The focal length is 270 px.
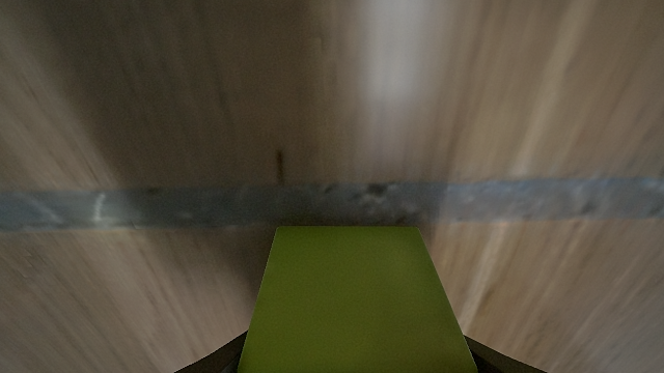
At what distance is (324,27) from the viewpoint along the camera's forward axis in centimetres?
7.3

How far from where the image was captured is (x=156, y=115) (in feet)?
0.281

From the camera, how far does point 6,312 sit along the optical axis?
5.46 inches

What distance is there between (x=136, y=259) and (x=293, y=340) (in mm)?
91

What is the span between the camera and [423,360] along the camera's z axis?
0.064 metres

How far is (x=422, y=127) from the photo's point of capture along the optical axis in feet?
0.286

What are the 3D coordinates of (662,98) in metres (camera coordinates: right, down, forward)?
(0.100, -0.027, 0.082)

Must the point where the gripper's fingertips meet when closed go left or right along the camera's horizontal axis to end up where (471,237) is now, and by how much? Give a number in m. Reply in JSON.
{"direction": "right", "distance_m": 0.051}

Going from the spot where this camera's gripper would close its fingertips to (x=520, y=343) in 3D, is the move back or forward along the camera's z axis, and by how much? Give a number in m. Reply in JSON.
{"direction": "forward", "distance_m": 0.053}

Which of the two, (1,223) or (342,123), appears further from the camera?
(1,223)

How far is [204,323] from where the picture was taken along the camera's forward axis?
143mm

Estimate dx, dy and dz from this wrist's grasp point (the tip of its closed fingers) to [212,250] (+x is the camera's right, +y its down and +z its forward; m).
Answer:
(-0.057, -0.028, 0.018)

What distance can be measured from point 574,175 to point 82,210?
0.603 ft

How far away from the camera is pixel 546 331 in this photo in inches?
5.71

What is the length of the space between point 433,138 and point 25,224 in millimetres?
161

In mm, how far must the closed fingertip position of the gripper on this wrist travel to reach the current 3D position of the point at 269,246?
47

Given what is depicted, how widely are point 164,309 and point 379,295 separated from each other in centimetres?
11.8

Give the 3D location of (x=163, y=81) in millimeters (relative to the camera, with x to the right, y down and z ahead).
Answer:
(-50, -31, 80)

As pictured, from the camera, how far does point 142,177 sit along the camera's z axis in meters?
0.097

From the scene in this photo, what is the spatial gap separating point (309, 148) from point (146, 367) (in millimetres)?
181

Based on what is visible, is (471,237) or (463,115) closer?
(463,115)

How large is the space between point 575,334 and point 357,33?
0.189 m

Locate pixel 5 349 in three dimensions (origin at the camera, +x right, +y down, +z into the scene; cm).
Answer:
(-19.0, 9.5, 15.7)

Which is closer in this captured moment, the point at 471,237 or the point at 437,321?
the point at 437,321

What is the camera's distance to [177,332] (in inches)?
5.79
